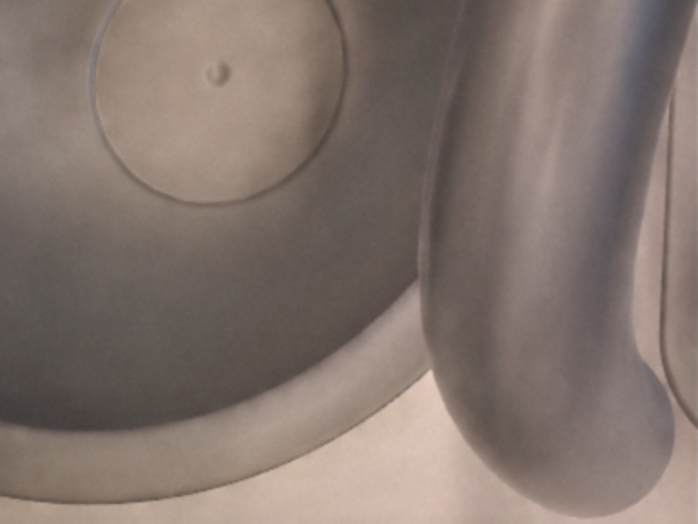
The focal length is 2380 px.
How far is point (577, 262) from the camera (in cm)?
20.0
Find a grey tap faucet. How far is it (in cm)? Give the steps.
Position in the image: (559, 158)
Edges: (426, 161), (652, 173)
Span in pixels = √((652 - 426)² + (173 - 161)²) = 226 px
Real span ≈ 1.9 cm
Depth = focal length · real span / span in pixels = 2380 · 1.9 / 226 = 20.0 cm
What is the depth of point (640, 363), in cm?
22.9
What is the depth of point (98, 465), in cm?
37.0
